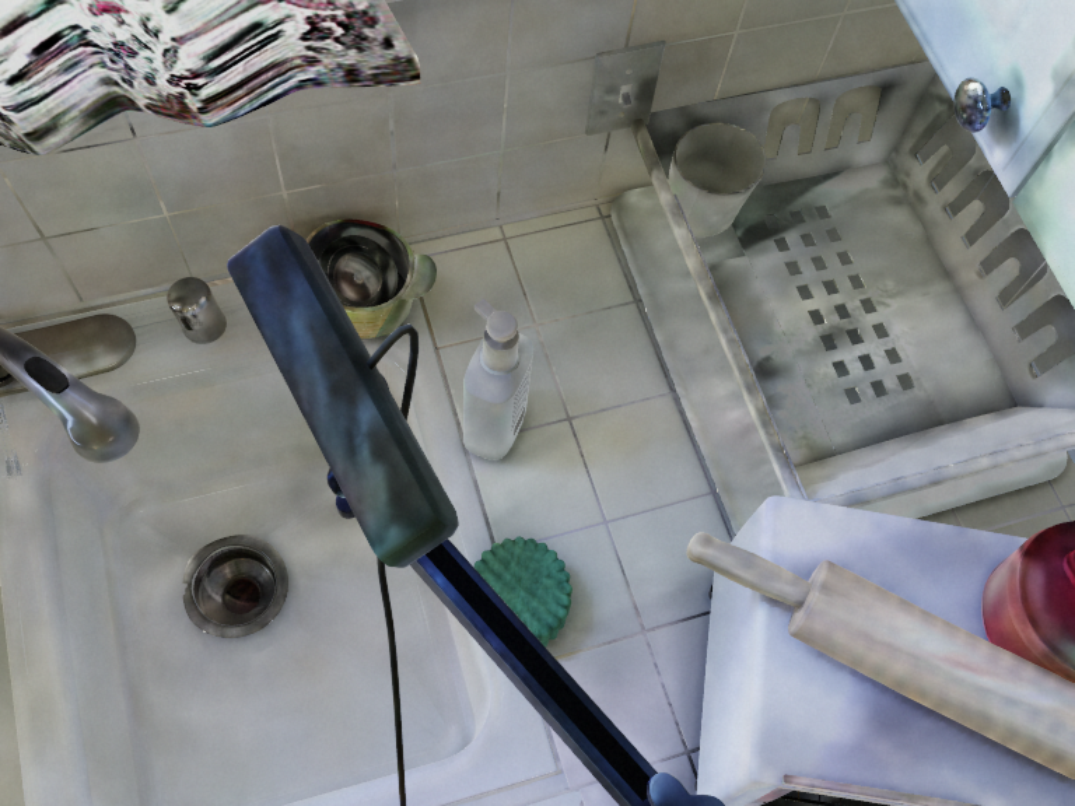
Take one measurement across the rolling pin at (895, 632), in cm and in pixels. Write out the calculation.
Actual span ≈ 6.0 cm
Edges: (873, 678), (911, 602)
Span in pixels = sqrt((911 - 873)^2 + (678 - 602)^2) = 85 px
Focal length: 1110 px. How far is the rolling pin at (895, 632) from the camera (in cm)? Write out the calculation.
Distance = focal length * actual span / span in pixels = 1110 * 6.0 / 85 = 78.4 cm
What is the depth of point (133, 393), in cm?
108.4
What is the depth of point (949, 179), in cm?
123.2
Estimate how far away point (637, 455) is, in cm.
109.4
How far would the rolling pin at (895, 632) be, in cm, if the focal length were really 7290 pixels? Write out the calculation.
Distance = focal length * actual span / span in pixels = 7290 * 6.0 / 85 = 514.6 cm
